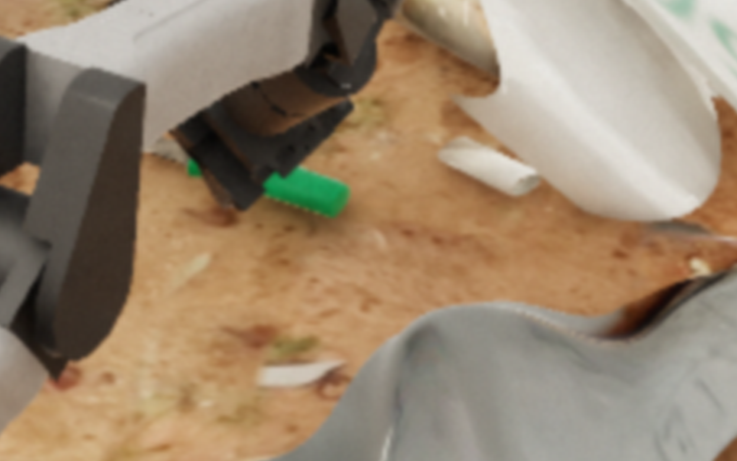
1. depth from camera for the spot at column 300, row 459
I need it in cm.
About 104.5 centimeters.
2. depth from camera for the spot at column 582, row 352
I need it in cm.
About 108.4 centimeters.
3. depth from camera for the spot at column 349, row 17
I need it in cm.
About 101.6 centimeters.
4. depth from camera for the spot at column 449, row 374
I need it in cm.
About 100.2 centimeters.
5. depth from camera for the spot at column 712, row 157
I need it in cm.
About 130.1 centimeters.
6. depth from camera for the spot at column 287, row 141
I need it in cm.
About 116.6 centimeters.
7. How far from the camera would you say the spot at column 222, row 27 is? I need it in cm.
About 92.1 centimeters.
